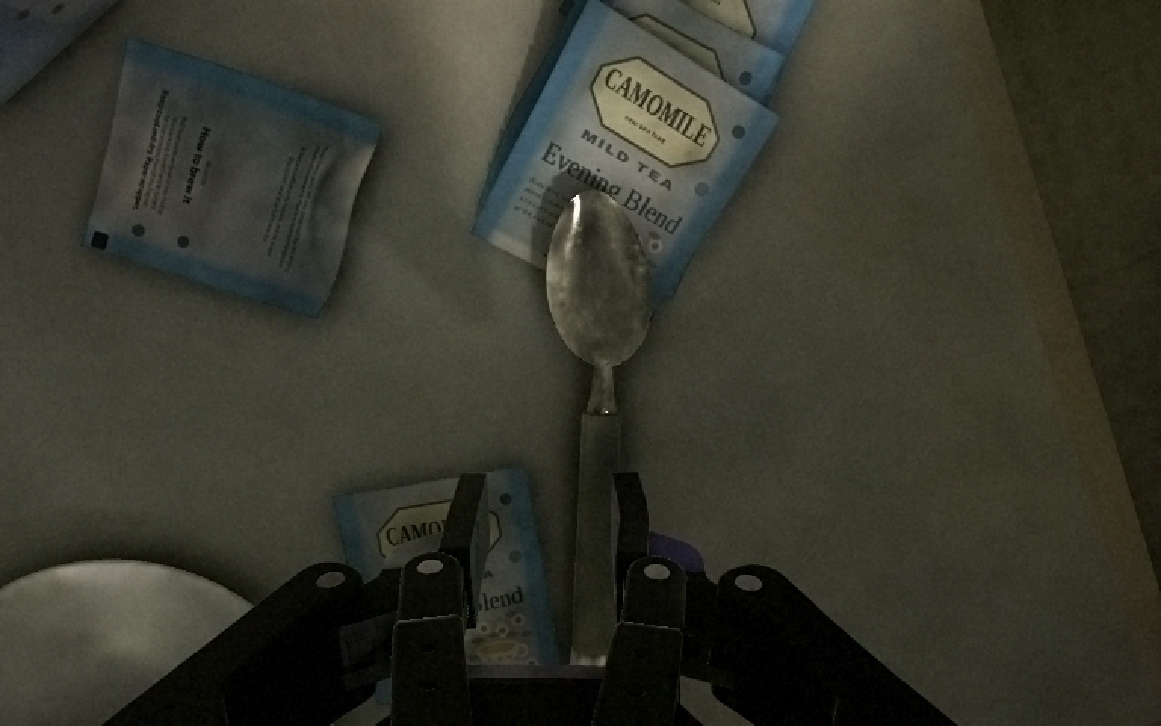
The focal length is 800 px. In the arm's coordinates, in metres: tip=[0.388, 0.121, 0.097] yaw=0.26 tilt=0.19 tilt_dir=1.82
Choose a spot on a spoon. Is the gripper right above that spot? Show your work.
Spoon: pixel (614, 291)
Going straight down, the gripper lands at: (557, 452)
Offset right in the image ≈ 0.018 m
Offset up in the image ≈ 0.053 m
Image right, in the arm's axes = (cos(yaw), sin(yaw)) = (cos(0.26), sin(0.26)) = (0.966, 0.257)
Image up, in the arm's axes = (-sin(yaw), cos(yaw)) = (-0.257, 0.966)
Move = offset right × image right + offset up × image up = 0.018 × (0.966, 0.257) + 0.053 × (-0.257, 0.966) = (0.004, 0.056) m
New position = tip + move = (0.388, 0.121) + (0.004, 0.056) = (0.392, 0.177) m
Length of the move = √(0.004² + 0.056²) = 0.056 m
Lined up (within 0.02 m)? 0.056 ≥ 0.02, so no
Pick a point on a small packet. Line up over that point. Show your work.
Small packet: pixel (281, 212)
Going straight down, the gripper lands at: (557, 452)
Offset right in the image ≈ -0.085 m
Offset up in the image ≈ 0.077 m
Image right, in the arm's axes = (cos(yaw), sin(yaw)) = (cos(0.26), sin(0.26)) = (0.966, 0.257)
Image up, in the arm's axes = (-sin(yaw), cos(yaw)) = (-0.257, 0.966)
Move = offset right × image right + offset up × image up = -0.085 × (0.966, 0.257) + 0.077 × (-0.257, 0.966) = (-0.102, 0.053) m
New position = tip + move = (0.388, 0.121) + (-0.102, 0.053) = (0.286, 0.174) m
Length of the move = √((-0.102)² + 0.053²) = 0.115 m
Lined up before the move (within 0.02 m)? 0.115 ≥ 0.02, so no
